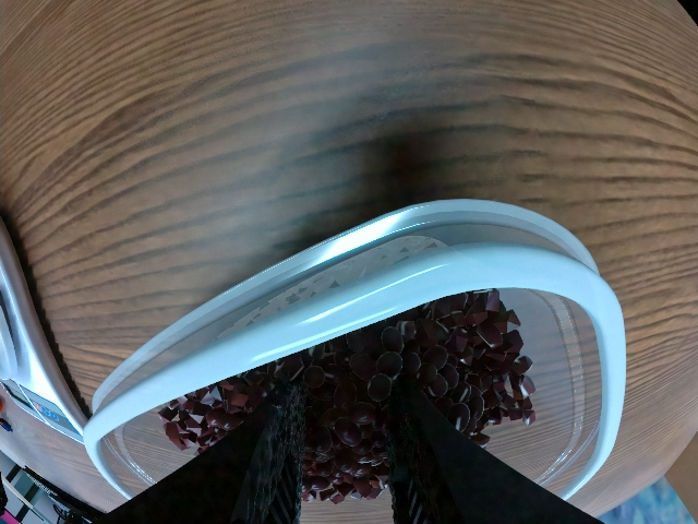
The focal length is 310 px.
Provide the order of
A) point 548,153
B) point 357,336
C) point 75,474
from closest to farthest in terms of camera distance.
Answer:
point 357,336
point 548,153
point 75,474

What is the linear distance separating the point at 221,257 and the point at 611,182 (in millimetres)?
175

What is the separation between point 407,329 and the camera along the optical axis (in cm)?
7.8

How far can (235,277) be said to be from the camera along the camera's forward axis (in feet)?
0.392

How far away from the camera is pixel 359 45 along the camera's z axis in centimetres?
9.0

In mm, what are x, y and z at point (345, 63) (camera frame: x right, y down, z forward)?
(-1, -69, 92)

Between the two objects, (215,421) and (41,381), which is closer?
(215,421)

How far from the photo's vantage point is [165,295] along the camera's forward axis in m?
0.123

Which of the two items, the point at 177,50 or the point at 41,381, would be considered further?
the point at 41,381

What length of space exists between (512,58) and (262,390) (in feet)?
0.478

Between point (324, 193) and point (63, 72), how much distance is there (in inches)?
6.19

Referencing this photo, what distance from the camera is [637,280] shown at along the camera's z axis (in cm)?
11.6

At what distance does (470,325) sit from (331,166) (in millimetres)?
73

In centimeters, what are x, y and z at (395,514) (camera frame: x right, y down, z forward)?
(1.3, 7.0, 6.4)

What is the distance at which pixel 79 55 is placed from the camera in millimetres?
84

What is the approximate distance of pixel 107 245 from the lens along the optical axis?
0.380ft

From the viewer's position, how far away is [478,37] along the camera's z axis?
3.38 inches
